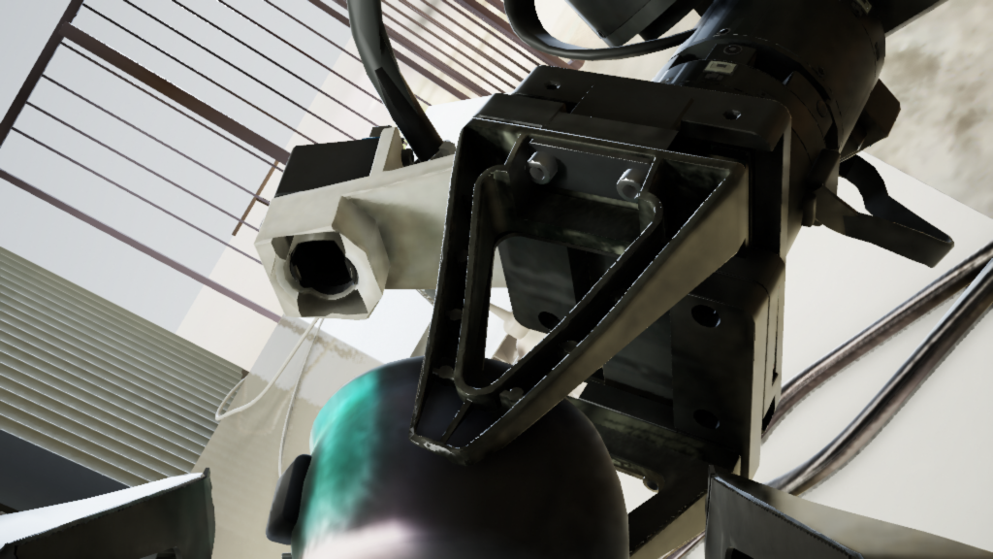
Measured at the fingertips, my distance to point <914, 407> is 280mm.
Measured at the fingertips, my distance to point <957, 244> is 324mm.
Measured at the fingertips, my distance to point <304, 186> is 121mm.
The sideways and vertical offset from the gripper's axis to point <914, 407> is 179mm to the right and 70mm down.
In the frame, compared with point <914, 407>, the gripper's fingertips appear lower.
